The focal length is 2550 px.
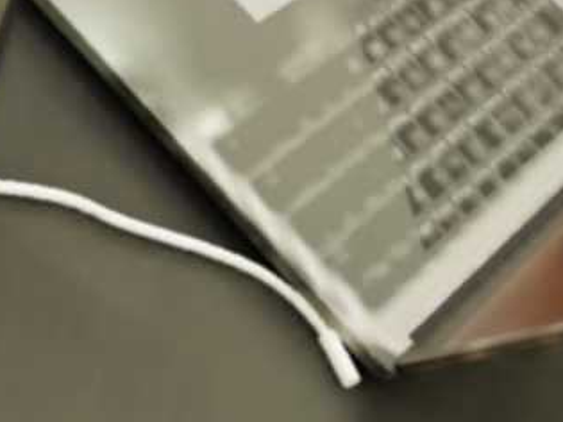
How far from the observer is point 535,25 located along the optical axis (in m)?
1.097

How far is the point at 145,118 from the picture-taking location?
0.895 meters

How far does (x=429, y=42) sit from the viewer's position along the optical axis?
1036 mm

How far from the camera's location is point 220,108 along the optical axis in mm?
918

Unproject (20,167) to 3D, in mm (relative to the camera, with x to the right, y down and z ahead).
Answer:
(-87, -15, 848)

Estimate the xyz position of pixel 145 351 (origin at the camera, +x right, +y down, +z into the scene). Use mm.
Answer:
(-44, 46, 831)

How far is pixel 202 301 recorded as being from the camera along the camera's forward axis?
2.838 ft

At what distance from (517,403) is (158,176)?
0.163 metres

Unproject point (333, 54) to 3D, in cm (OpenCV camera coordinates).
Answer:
(2.0, -6.0, 98.6)

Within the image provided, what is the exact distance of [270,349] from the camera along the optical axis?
87.2 centimetres

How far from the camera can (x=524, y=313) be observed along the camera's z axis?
88.7cm

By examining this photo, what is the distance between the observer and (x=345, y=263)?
0.909 meters

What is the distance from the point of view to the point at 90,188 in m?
0.864
